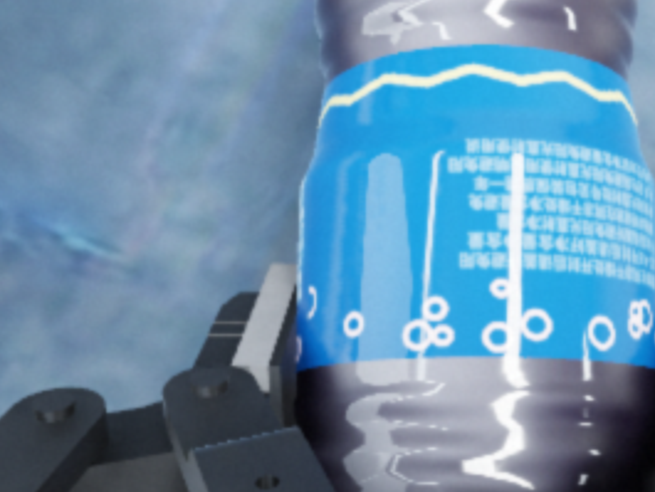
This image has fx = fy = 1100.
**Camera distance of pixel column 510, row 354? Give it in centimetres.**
Approximately 14.0 cm

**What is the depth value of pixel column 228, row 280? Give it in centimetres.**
Approximately 27.7 cm

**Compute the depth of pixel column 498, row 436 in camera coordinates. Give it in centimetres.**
Approximately 13.8 cm

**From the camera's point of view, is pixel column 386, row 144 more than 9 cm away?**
Yes

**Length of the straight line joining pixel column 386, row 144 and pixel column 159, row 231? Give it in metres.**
Approximately 0.129 m

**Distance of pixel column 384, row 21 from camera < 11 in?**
Yes

